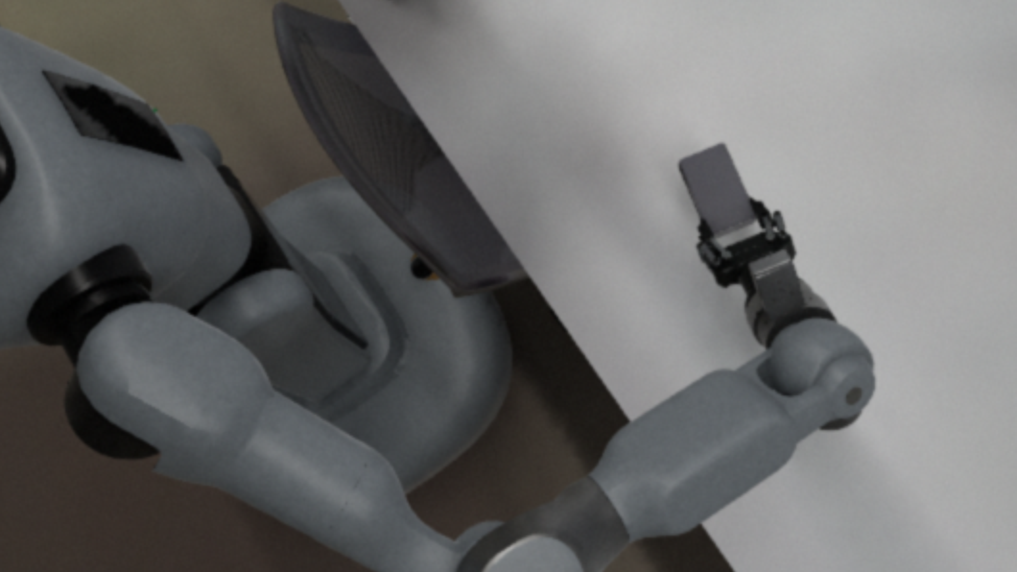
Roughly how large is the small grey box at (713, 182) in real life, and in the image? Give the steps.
Physical size ~ 10.3 cm
Edges: (700, 151), (734, 231)
Apparent size = sqrt((734 - 700)**2 + (231 - 151)**2) = 87 px
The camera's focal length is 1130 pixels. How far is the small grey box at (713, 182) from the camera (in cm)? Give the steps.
Distance = focal length * physical size / apparent size = 1130 * 10.3 / 87 = 133.8 cm
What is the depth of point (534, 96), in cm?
147.5
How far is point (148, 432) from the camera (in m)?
0.86
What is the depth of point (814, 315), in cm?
110.8
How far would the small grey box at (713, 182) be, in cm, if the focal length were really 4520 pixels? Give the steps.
Distance = focal length * physical size / apparent size = 4520 * 10.3 / 87 = 535.1 cm
